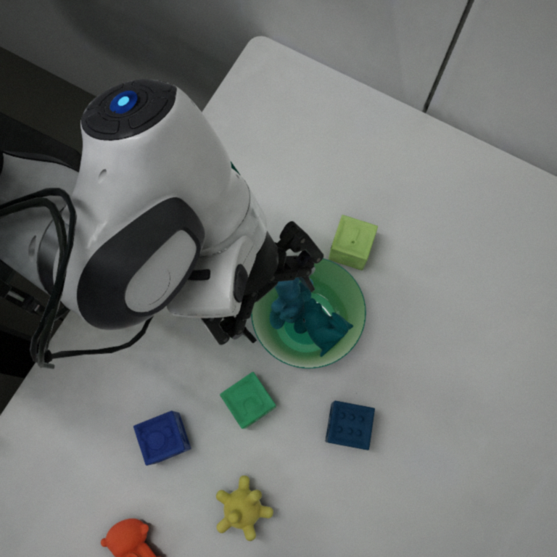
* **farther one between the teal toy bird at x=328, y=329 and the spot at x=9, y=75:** spot at x=9, y=75
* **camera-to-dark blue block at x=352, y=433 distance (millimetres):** 739
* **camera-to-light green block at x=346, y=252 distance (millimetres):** 802
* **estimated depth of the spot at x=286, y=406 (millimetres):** 801
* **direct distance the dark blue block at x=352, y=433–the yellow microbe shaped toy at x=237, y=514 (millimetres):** 175
